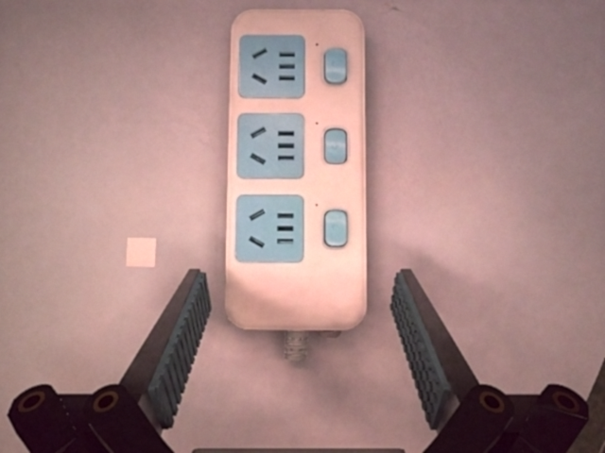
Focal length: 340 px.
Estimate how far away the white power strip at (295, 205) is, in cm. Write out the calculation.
True span: about 18.1 cm
Opposite edges: (295, 9), (295, 361)
Span in pixels = 361 - 9 = 352 px
Distance from the camera = focal length * true span / span in pixels = 340 * 18.1 / 352 = 17.5 cm
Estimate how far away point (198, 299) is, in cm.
14.5
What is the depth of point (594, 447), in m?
0.801
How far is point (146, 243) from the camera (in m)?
0.169
